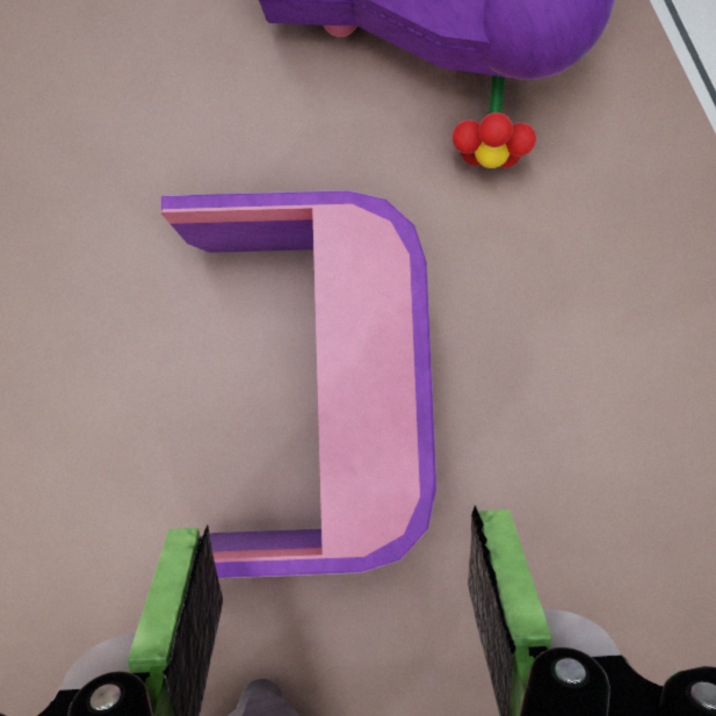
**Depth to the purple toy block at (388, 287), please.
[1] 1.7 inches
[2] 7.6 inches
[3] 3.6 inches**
2

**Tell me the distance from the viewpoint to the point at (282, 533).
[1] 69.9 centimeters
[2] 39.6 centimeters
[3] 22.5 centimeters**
3

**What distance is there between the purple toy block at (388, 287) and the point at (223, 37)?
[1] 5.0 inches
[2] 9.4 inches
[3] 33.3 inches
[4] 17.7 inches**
1

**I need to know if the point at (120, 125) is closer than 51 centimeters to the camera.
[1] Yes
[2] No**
1

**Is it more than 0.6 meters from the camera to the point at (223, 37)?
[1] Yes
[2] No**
2

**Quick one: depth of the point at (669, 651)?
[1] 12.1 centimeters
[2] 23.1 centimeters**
2

